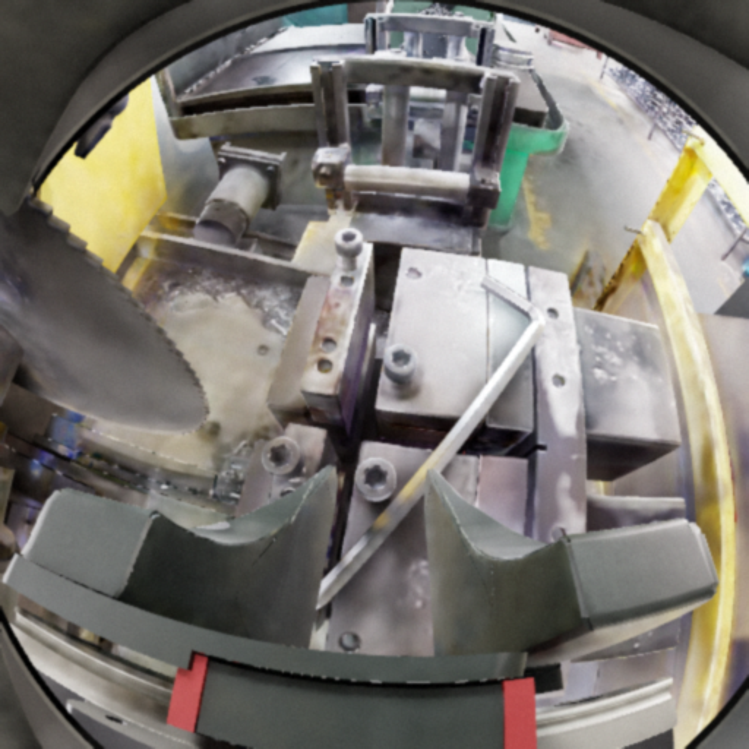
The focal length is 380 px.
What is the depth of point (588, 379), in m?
0.204
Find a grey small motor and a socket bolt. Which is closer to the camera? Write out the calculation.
Grey small motor: at (252, 171), depth ≈ 77.8 cm
Socket bolt: at (367, 480), depth ≈ 14.5 cm
Depths: 14.5 < 77.8
Closer: socket bolt
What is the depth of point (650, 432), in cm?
18.6
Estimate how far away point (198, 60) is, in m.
1.143
